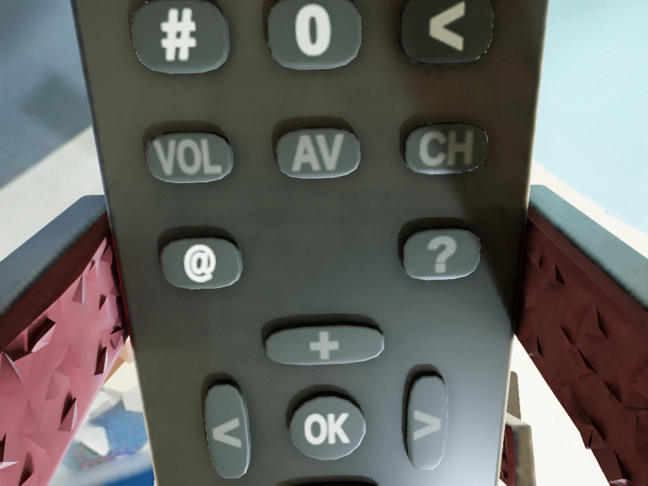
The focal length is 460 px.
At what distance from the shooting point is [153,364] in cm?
6.2

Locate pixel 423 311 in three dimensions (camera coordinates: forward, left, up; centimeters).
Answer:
(6.1, -1.3, -0.9)

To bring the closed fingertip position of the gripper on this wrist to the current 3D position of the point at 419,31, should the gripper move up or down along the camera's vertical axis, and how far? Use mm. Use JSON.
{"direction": "up", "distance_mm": 23}

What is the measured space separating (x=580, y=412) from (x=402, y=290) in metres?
0.023

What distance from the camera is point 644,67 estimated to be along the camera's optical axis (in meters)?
0.314

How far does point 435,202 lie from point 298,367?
0.029 m

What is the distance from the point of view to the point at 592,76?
33.1 centimetres

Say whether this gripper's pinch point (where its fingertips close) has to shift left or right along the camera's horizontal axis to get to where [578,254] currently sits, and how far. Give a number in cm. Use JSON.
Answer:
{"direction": "right", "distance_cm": 2.9}

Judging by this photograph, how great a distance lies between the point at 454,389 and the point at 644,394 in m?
0.028

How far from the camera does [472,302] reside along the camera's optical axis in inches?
2.39

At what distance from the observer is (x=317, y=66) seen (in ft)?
0.167

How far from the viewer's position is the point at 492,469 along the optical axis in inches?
2.69

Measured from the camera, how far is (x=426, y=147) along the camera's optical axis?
0.054 meters

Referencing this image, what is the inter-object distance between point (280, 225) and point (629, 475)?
4.3cm

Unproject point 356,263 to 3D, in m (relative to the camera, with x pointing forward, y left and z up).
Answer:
(0.059, -0.004, -0.003)

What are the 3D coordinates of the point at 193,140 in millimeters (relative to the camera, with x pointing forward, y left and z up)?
(53, 15, 12)

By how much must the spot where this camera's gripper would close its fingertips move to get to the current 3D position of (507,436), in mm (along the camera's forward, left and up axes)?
(61, -54, -56)

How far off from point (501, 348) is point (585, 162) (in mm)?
386

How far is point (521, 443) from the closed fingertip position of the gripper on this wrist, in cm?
10.1

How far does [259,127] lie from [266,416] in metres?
0.039

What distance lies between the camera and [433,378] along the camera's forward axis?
6.2 centimetres

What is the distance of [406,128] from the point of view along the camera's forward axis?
5.4cm
